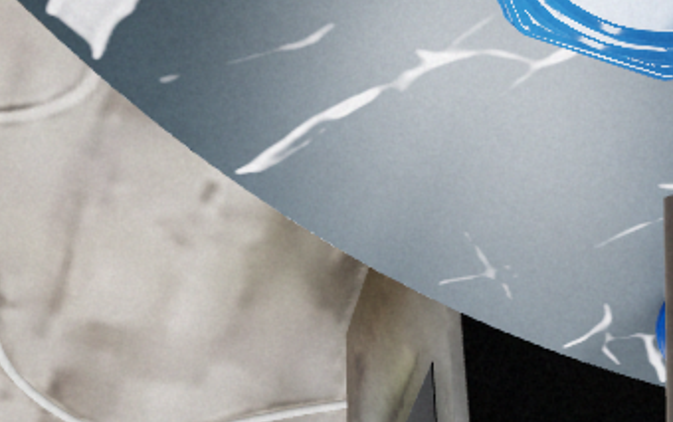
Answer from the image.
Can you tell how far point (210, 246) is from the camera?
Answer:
1.48m
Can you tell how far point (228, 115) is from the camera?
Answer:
0.32m
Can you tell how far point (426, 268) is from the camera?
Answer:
0.37m
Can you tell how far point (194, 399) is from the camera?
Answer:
1.71m
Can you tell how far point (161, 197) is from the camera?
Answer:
1.41m
